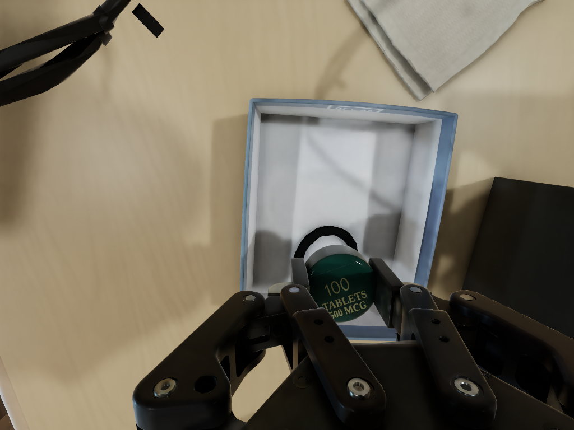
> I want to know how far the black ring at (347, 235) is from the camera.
The depth is 235 mm.
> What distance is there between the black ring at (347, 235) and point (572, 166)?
Roughly 191 mm.
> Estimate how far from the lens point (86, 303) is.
260 mm, roughly.
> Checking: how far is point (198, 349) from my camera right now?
About 86 mm.
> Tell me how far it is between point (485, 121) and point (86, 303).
Roughly 370 mm in a straight line.
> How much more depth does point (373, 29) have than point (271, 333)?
by 91 mm
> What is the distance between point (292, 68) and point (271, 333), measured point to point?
Approximately 188 mm.
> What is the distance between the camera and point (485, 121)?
About 227 mm from the camera.
